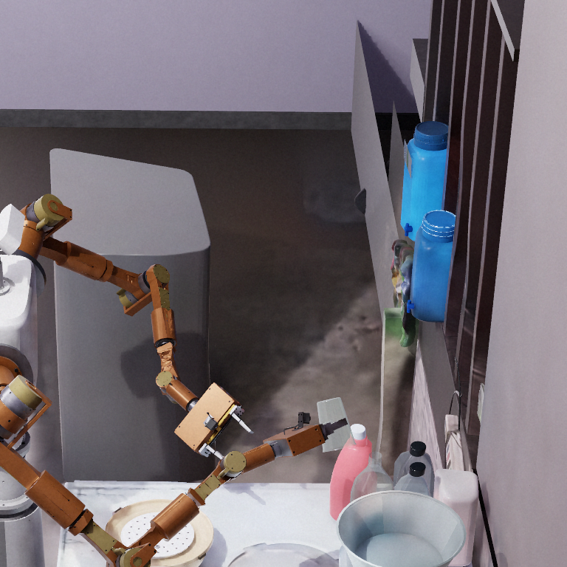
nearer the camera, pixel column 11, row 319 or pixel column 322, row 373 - pixel column 11, row 319
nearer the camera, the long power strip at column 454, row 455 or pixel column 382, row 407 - the long power strip at column 454, row 455
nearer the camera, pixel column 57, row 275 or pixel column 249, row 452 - pixel column 249, row 452
